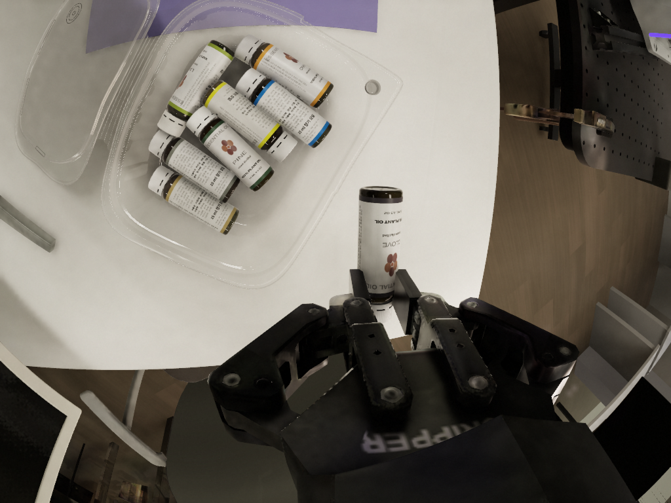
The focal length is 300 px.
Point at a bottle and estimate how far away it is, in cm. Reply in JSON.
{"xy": [377, 239], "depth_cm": 15.2}
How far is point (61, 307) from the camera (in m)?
0.234
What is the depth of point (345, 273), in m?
0.288
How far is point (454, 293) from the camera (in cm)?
32.9
